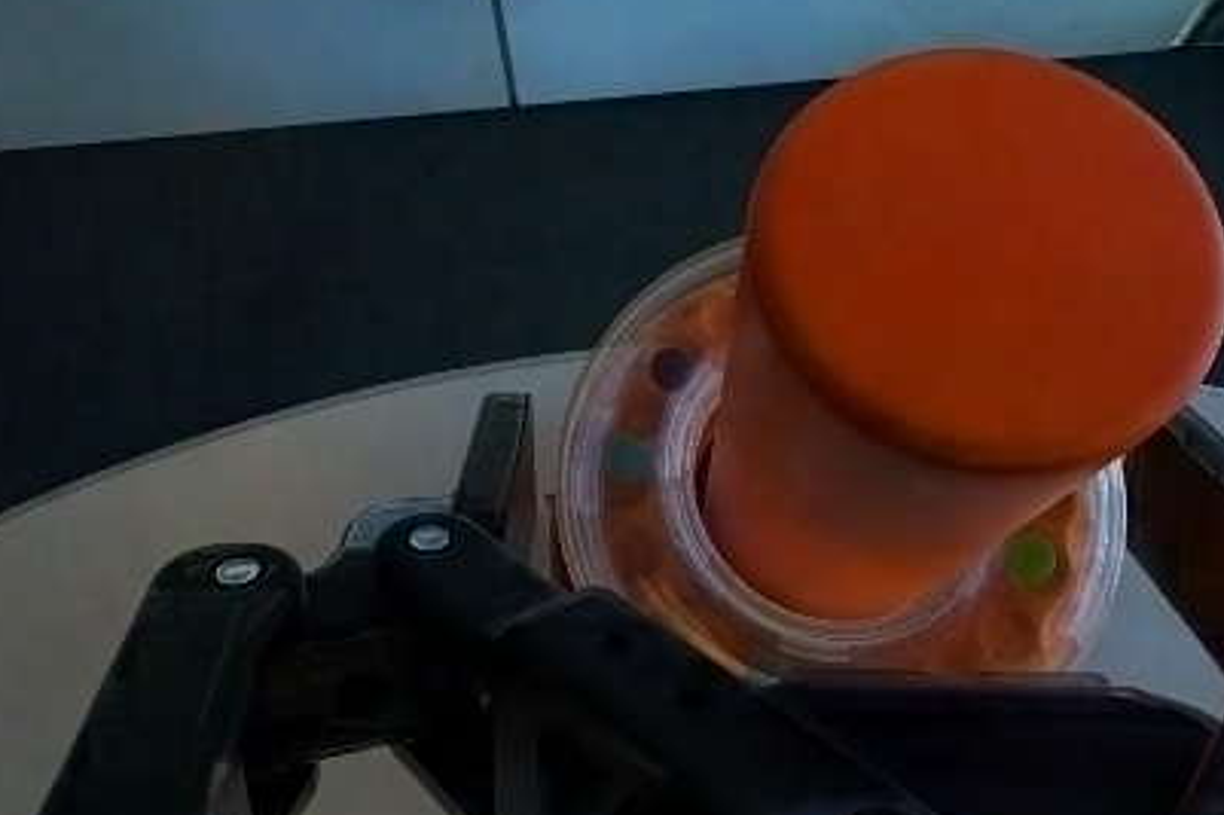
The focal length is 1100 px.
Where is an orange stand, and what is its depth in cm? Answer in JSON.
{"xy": [978, 297], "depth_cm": 8.8}
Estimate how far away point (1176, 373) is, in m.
0.09
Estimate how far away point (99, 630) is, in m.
0.27
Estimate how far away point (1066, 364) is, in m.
0.09
